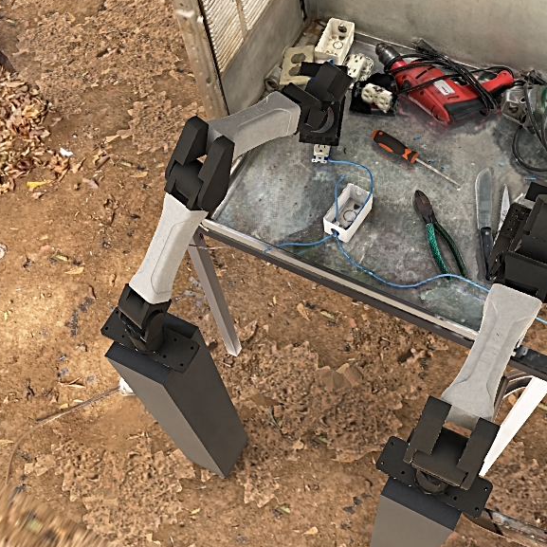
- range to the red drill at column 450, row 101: 5.2 feet.
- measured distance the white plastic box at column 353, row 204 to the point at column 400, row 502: 2.1 feet.
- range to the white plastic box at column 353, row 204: 5.1 feet.
